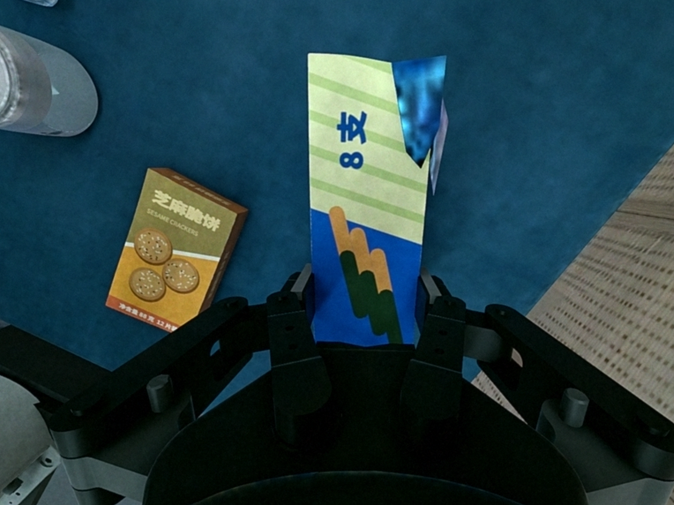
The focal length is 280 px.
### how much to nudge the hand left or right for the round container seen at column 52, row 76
left by 0.238 m

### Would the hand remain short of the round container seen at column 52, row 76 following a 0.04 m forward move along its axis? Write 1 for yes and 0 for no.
1

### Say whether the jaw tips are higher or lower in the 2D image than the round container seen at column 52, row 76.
lower

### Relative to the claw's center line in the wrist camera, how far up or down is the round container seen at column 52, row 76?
up by 0.126 m

